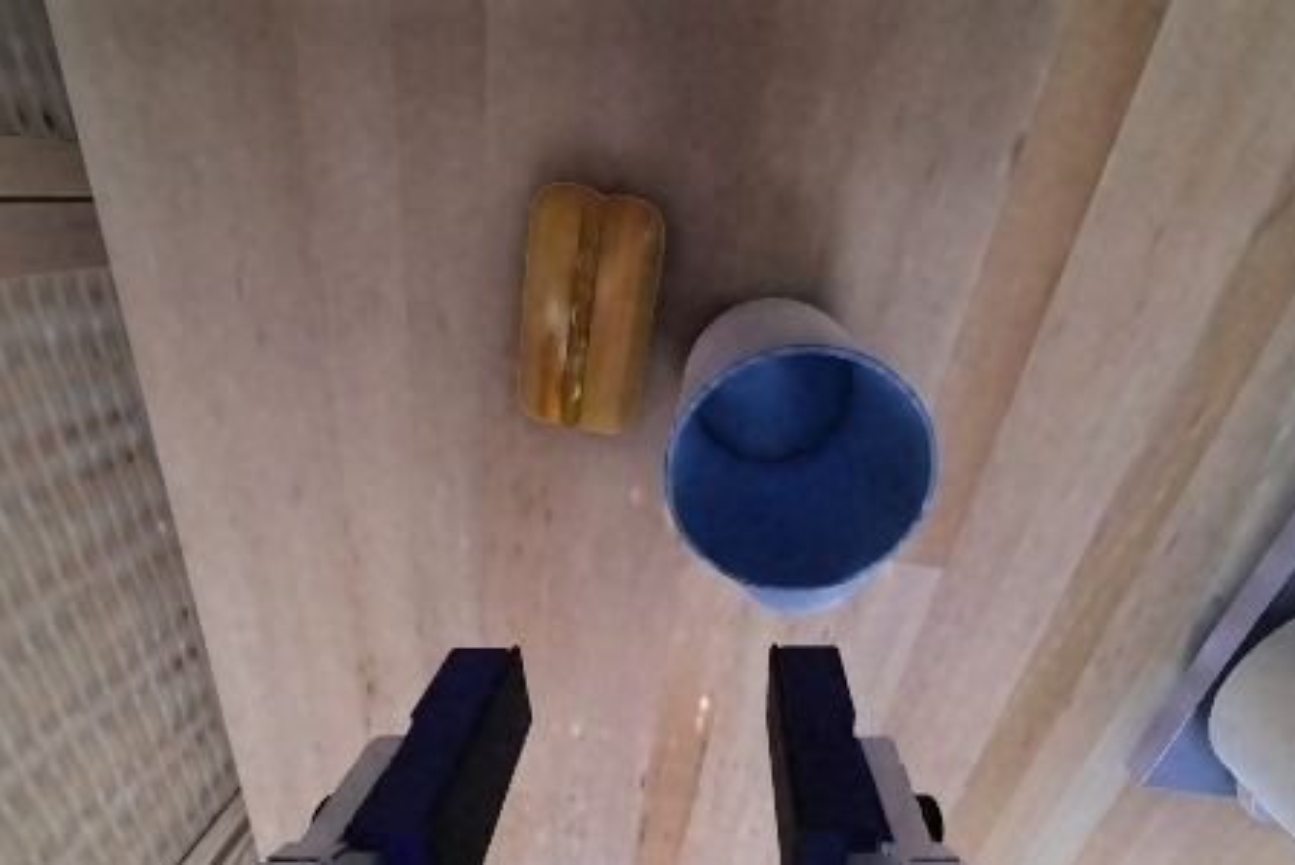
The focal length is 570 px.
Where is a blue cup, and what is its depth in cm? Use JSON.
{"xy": [779, 499], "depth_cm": 23.5}
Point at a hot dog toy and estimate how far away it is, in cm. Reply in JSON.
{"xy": [599, 284], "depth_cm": 21.5}
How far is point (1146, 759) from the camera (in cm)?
34.6
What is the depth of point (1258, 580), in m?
0.30
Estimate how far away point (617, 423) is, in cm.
24.0
